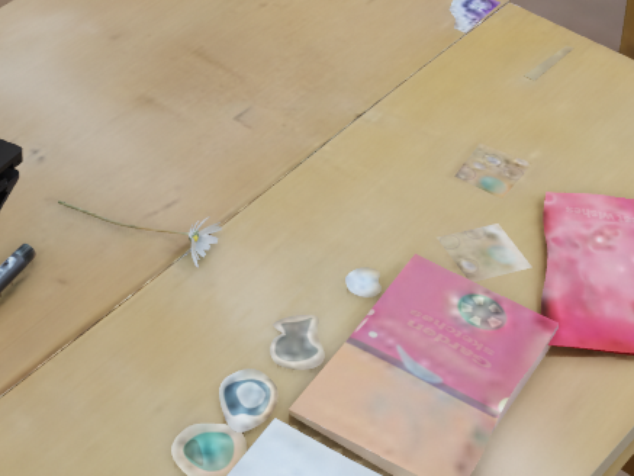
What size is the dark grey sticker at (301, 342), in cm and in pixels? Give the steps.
True span: about 4.6 cm
Edge pixels: (271, 342), (320, 342)
Apparent span = 320 - 271 = 49 px
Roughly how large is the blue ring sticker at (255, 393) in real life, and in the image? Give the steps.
True span: about 5.8 cm
Edge pixels: (221, 411), (275, 384)
Apparent span = sqrt((275 - 221)^2 + (411 - 384)^2) = 60 px
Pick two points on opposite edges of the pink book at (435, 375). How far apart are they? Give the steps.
True span: about 15.6 cm
Edge pixels: (356, 326), (502, 417)
Apparent span = sqrt((502 - 356)^2 + (417 - 326)^2) = 172 px
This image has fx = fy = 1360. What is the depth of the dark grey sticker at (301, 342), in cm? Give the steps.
Distance from the camera = focal length * true span / apparent span = 1360 * 4.6 / 49 = 127.7 cm
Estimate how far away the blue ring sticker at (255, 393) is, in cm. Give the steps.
Distance from the camera = focal length * true span / apparent span = 1360 * 5.8 / 60 = 131.5 cm
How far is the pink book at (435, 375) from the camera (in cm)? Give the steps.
Distance from the camera = focal length * true span / apparent span = 1360 * 15.6 / 172 = 123.3 cm
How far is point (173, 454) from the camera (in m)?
1.185
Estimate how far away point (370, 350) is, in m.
1.245
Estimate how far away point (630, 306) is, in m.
1.293
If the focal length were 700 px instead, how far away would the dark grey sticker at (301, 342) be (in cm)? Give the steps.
Distance from the camera = focal length * true span / apparent span = 700 * 4.6 / 49 = 65.7 cm
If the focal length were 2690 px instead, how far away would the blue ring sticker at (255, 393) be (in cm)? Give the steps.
Distance from the camera = focal length * true span / apparent span = 2690 * 5.8 / 60 = 260.0 cm
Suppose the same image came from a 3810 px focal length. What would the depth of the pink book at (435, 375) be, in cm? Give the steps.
Distance from the camera = focal length * true span / apparent span = 3810 * 15.6 / 172 = 345.6 cm
